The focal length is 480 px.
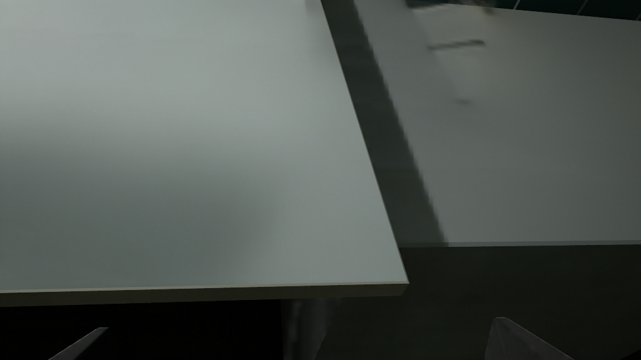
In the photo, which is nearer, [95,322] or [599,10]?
[599,10]

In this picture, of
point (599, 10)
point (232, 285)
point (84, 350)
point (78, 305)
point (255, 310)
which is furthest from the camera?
point (78, 305)

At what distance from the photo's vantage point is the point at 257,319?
45.4 centimetres

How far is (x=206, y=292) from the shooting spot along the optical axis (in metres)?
0.266

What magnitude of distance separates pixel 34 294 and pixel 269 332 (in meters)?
0.799

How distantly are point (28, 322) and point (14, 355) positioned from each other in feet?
0.208

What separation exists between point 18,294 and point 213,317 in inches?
31.26

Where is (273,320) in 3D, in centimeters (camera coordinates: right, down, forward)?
(-10.1, 30.1, 102.0)

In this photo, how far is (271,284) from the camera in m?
0.269

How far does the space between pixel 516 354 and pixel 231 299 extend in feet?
0.667

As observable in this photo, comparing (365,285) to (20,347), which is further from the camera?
(20,347)

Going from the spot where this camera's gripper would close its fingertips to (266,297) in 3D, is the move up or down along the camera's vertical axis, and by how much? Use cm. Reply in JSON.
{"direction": "down", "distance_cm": 3.0}

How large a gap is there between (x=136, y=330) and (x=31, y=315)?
0.206 meters

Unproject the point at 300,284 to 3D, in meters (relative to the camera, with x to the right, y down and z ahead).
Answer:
(-0.011, 0.060, 0.272)

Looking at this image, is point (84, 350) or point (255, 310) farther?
point (255, 310)

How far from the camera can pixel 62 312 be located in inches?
37.79

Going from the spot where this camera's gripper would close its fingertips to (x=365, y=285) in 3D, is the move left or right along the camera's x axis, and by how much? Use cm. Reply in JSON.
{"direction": "right", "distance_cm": 3.1}

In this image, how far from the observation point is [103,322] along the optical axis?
0.961 m

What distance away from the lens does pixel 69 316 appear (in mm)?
957

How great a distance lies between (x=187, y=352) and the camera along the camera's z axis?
3.118 ft

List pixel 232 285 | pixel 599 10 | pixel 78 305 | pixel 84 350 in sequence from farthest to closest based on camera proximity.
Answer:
pixel 78 305, pixel 599 10, pixel 232 285, pixel 84 350

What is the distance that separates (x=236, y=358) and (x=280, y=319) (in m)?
0.497

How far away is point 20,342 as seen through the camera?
2.998 feet

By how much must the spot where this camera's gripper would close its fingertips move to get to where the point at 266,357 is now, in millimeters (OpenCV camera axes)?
(-105, 323, 856)

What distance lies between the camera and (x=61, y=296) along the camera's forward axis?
0.253 metres

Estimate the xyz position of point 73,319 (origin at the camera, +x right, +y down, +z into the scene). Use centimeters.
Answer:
(-49.5, 27.9, 95.6)

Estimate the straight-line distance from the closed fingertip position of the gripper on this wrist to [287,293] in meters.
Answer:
0.168
